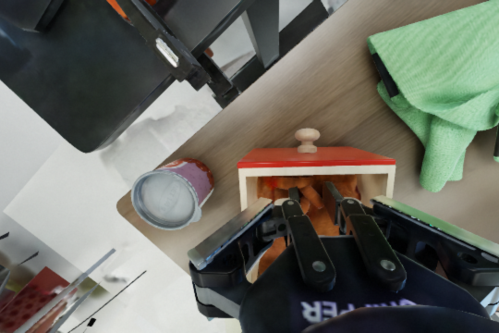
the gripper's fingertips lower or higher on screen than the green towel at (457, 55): lower
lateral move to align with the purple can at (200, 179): left by 4 inches
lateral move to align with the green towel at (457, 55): right by 5 inches
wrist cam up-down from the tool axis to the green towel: up by 4 inches
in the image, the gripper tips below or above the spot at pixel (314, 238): above
